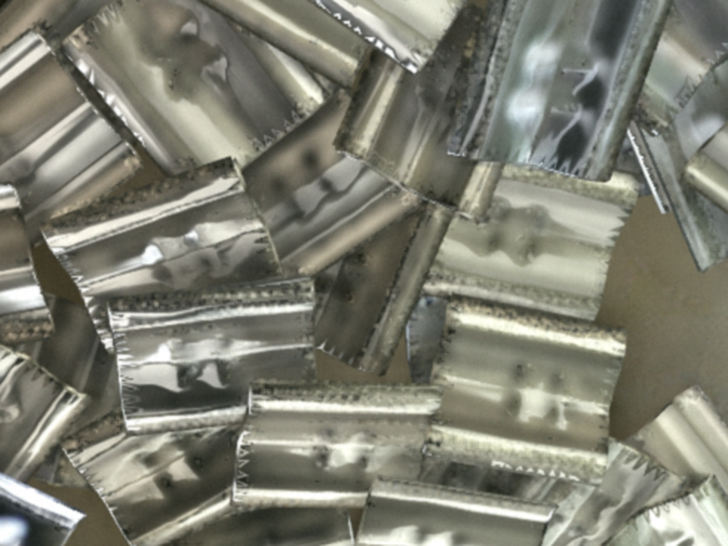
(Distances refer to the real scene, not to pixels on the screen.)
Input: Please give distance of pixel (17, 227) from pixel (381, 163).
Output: Close to 1.2 inches.
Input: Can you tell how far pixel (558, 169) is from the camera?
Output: I'd say 4.4 inches.
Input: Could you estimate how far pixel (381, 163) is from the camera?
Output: 4.3 inches, roughly.
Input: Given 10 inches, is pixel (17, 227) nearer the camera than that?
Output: yes
